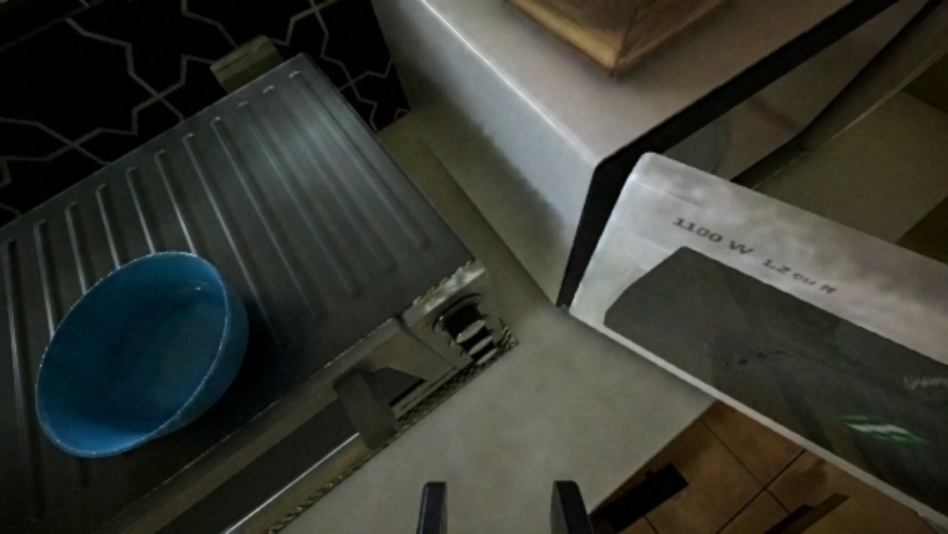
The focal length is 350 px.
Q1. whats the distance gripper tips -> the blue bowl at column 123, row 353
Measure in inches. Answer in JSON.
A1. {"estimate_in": 10.9}

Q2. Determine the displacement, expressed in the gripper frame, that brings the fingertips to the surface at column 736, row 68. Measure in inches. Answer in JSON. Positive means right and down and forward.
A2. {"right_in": 6.0, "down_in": -5.8, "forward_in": 6.4}

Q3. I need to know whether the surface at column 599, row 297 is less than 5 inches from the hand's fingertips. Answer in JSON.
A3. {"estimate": false}

